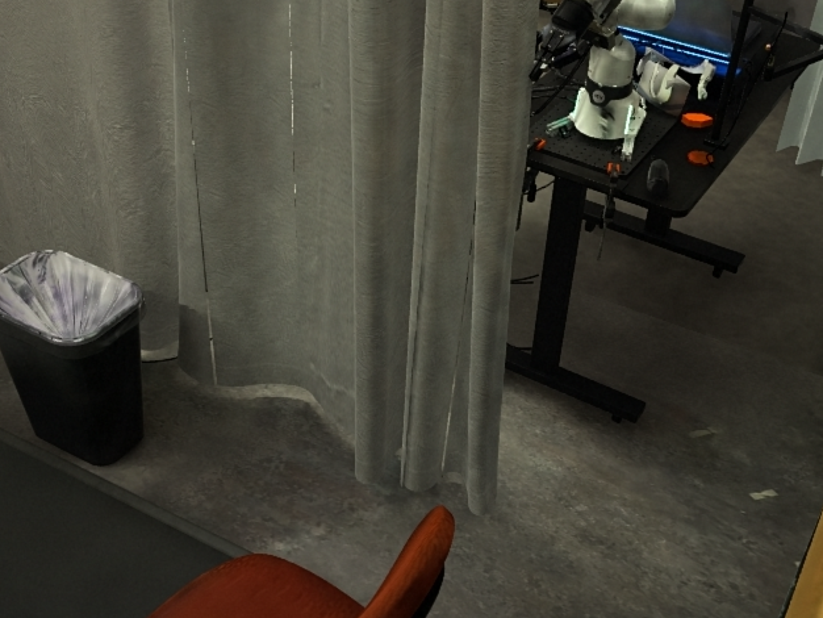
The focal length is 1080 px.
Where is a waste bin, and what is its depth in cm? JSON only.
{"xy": [88, 328], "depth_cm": 292.0}
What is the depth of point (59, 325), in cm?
293.2
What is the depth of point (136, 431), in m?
3.038
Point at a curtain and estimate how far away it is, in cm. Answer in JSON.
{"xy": [342, 329], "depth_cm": 291.5}
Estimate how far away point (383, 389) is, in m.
2.754
